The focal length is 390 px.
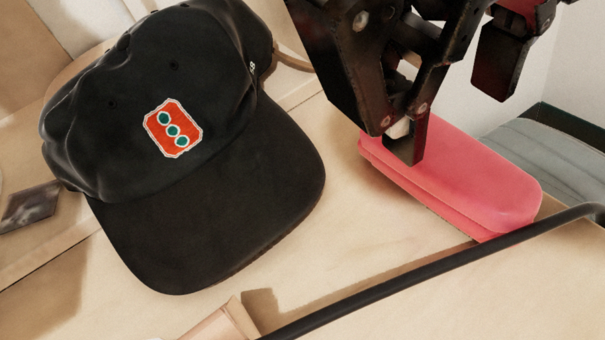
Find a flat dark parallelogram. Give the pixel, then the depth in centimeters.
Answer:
(19, 206), 32.4 centimeters

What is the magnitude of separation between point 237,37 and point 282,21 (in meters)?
0.070

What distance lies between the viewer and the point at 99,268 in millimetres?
282

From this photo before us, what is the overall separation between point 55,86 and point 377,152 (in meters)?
0.351

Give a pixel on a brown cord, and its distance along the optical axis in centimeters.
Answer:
(277,51), 35.6 centimeters

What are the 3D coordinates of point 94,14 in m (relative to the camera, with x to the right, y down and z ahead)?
(-0.236, -0.177, 0.441)

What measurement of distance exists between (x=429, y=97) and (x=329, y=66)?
4.8 cm

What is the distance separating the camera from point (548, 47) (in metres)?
1.018

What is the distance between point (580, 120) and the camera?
3.549 feet

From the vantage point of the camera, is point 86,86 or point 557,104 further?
point 557,104

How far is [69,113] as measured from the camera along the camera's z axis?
10.08 inches

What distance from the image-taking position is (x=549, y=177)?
33.35 inches

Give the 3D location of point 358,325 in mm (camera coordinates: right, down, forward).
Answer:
(30, 84, 210)

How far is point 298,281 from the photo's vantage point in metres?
0.236

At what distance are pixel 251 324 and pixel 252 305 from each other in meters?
0.023

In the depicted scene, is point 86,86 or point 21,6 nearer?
point 86,86

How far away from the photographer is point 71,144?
252 mm

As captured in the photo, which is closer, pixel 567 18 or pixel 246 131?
pixel 246 131

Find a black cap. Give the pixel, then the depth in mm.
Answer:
(151, 144), 265 mm

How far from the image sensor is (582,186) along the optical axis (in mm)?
824
